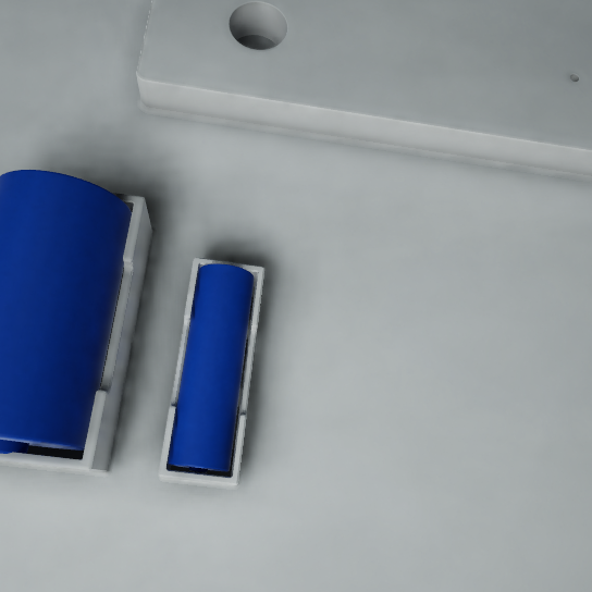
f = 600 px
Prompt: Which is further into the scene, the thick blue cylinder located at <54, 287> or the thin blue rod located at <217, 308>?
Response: thin blue rod

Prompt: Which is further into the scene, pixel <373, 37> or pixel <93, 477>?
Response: pixel <373, 37>

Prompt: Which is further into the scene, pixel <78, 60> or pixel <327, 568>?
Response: pixel <78, 60>

